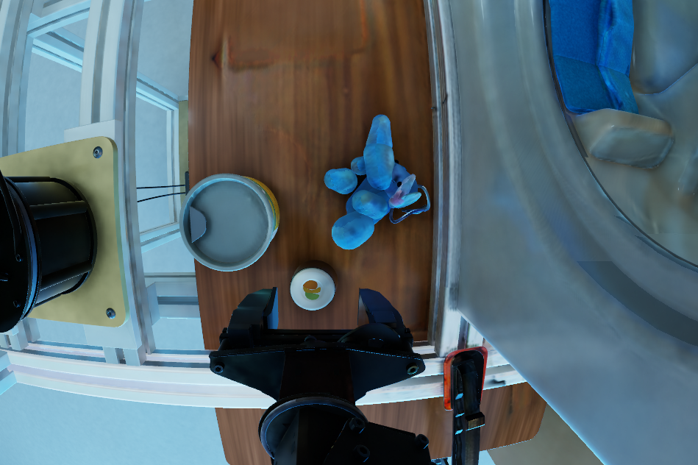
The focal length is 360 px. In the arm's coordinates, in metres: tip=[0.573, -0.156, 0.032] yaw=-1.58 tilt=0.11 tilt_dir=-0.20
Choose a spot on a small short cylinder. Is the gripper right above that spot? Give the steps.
Small short cylinder: pixel (308, 287)
Going straight down, the gripper lands at: (317, 282)
Offset right in the picture ≈ -0.006 m
Offset up in the picture ≈ -0.003 m
Picture right, in the arm's axes = (cos(yaw), sin(yaw)) = (cos(-1.58), sin(-1.58)) = (-0.009, -1.000)
Picture up, in the arm's axes = (-sin(yaw), cos(yaw)) = (1.000, -0.009)
Move = offset right × picture right + offset up × picture up = -0.006 × (-0.009, -1.000) + (-0.003) × (1.000, -0.009) = (-0.003, 0.006) m
Target = tip + move = (0.573, -0.156) + (-0.003, 0.006) = (0.570, -0.150) m
Distance to move = √((-0.003)² + 0.006²) = 0.007 m
Lined up (within 0.02 m)? 0.007 < 0.02, so yes
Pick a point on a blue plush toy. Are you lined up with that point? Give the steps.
Blue plush toy: pixel (399, 186)
Going straight down, the gripper lands at: (317, 282)
Offset right in the picture ≈ 0.056 m
Offset up in the picture ≈ 0.073 m
Picture right, in the arm's axes = (cos(yaw), sin(yaw)) = (cos(-1.58), sin(-1.58)) = (-0.009, -1.000)
Picture up, in the arm's axes = (-sin(yaw), cos(yaw)) = (1.000, -0.009)
Move = offset right × picture right + offset up × picture up = 0.056 × (-0.009, -1.000) + 0.073 × (1.000, -0.009) = (0.072, -0.057) m
Target = tip + move = (0.573, -0.156) + (0.072, -0.057) = (0.645, -0.213) m
Distance to move = √(0.072² + (-0.057)²) = 0.092 m
Lined up (within 0.02 m)? 0.092 ≥ 0.02, so no
